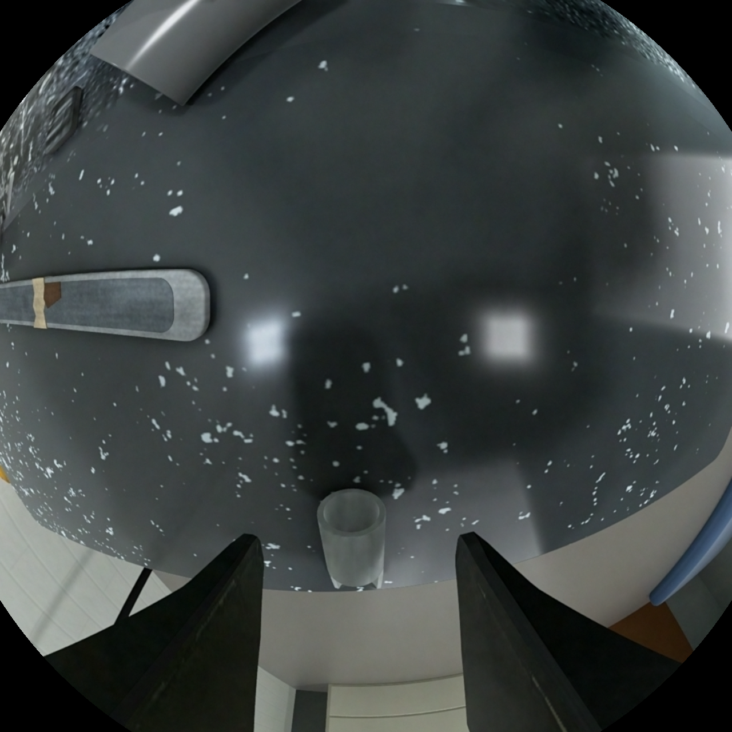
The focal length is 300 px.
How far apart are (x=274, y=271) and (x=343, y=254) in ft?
0.059

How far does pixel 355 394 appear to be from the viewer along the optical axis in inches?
3.24

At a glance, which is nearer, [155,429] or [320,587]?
[155,429]

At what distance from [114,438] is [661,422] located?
0.242 m

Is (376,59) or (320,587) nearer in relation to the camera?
(376,59)

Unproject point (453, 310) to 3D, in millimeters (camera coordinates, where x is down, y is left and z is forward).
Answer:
(-14, -23, 74)

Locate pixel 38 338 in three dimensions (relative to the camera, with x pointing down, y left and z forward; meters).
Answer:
(-0.012, 0.146, 0.075)

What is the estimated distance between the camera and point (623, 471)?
98 millimetres

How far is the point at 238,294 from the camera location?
7.3cm

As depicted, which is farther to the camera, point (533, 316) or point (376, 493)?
point (376, 493)

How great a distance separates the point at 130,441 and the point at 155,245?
0.248ft

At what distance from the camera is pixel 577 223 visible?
65 mm

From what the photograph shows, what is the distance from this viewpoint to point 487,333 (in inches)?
3.01

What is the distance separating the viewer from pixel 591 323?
7.5 cm

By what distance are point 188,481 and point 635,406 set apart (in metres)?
0.180

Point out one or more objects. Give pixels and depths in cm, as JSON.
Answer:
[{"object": "short hollow cylinder", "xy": [356, 520], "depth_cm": 9.7}, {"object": "long flat gray bar", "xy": [135, 312], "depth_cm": 6.8}]

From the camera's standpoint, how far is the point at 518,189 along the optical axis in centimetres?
6.3

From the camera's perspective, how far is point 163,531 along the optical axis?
109 mm
